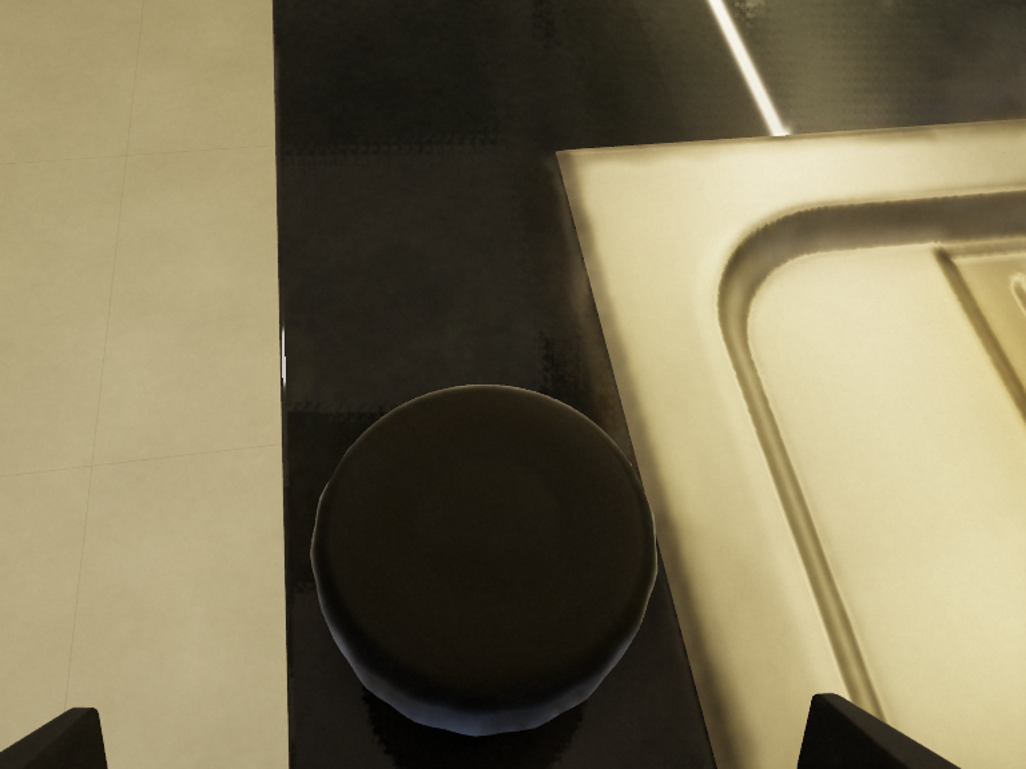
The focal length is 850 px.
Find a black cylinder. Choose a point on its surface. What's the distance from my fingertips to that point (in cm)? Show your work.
Where the fingertips would meet: at (460, 740), depth ≈ 10.8 cm
Black cylinder: at (460, 606), depth ≈ 11.8 cm
Ahead = object depth - fingertip depth = 11.8 - 10.8 = 1.0 cm
Right of the fingertips ≈ -0.1 cm
Down from the fingertips ≈ -1.5 cm
Total distance = √(ahead² + right² + down²) = √(1.0² + (-0.1)² + (-1.5)²) = 1.8 cm
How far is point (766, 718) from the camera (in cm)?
15.9
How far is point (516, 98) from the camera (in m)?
0.254
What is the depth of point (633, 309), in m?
0.211
